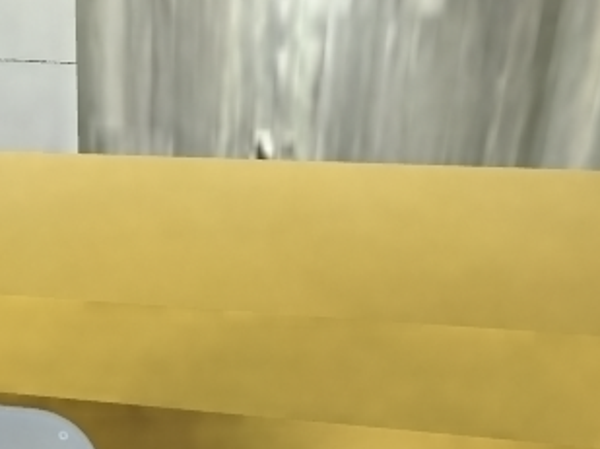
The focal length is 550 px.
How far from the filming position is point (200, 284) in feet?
0.220

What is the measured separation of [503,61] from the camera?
0.874 meters

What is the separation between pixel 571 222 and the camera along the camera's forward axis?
0.379ft

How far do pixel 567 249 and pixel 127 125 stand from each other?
31.53 inches

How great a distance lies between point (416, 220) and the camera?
0.108 meters

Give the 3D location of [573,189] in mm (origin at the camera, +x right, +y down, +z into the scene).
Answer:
(57, -9, 148)

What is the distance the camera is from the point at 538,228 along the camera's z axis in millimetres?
109

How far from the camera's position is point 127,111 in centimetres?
80.9

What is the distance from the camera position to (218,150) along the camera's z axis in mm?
848

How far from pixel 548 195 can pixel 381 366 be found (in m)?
0.088

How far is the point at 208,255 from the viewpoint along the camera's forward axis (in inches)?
3.06

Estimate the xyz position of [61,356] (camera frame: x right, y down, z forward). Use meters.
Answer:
(-0.029, 0.016, 0.060)

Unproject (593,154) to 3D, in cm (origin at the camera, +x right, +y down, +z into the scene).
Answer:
(38.6, -10.4, 93.0)

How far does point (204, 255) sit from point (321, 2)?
80.4 centimetres

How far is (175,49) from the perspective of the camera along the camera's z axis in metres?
0.796
